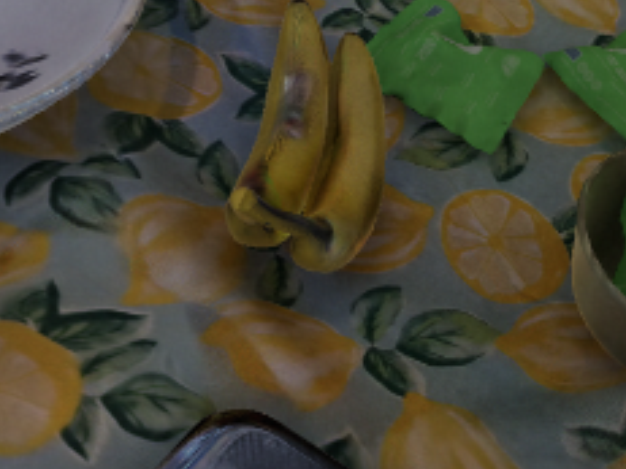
> So how far away from us is the bananas at pixel (x=340, y=174) in this picture? Answer in millimetres. Digits only.
695
> So how far away from us is the green packet at pixel (x=481, y=85) in this picture? Answer in millimetres. Digits only.
791
> So how far away from us is the surface at (x=23, y=210) in this picture? Answer in millimetres. Digits only.
673
> So how far away from us is the surface at (x=44, y=413) in this picture? Answer in millimetres. Digits only.
605
> So how far away from us is the surface at (x=17, y=50) in this picture? Answer in millimetres. Digits only.
727
